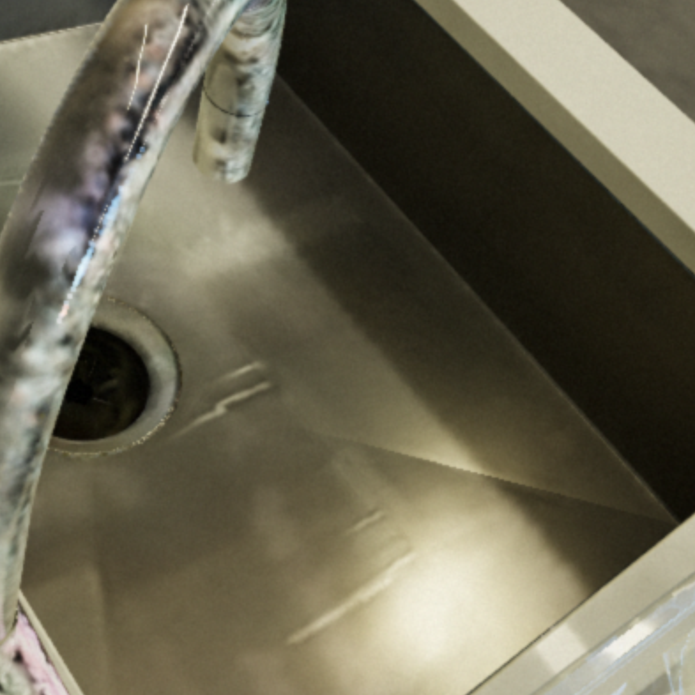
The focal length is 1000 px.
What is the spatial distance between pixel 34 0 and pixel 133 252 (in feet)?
0.706

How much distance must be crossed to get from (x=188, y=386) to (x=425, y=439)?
0.153 meters

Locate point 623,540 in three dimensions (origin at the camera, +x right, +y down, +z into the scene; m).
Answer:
(0.173, 0.121, 0.628)

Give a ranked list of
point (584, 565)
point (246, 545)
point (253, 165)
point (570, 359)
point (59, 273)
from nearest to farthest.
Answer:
point (59, 273) < point (246, 545) < point (584, 565) < point (570, 359) < point (253, 165)

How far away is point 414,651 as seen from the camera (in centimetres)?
53.9

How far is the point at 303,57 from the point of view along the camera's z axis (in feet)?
2.522

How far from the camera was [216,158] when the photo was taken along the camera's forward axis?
10.57 inches

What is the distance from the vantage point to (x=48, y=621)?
490 millimetres

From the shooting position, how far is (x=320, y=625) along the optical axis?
533 millimetres

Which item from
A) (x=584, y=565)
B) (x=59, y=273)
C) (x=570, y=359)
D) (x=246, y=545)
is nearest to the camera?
(x=59, y=273)

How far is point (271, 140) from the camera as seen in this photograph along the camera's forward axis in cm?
75.5

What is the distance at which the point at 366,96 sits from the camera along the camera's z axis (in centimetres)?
73.0

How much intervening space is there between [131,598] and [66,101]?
1.327ft

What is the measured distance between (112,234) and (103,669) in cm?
38.8

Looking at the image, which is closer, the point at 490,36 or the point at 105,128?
the point at 105,128

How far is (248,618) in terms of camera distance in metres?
0.524

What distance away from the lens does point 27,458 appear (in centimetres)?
15.8

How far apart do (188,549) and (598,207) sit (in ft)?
1.038

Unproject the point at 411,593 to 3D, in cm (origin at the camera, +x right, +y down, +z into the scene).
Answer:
(3.6, 13.8, 56.1)

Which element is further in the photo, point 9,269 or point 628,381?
point 628,381

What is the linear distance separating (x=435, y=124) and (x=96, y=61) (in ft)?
1.829

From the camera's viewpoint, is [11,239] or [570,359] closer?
[11,239]

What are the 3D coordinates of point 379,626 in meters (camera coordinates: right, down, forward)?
(0.017, 0.152, 0.543)
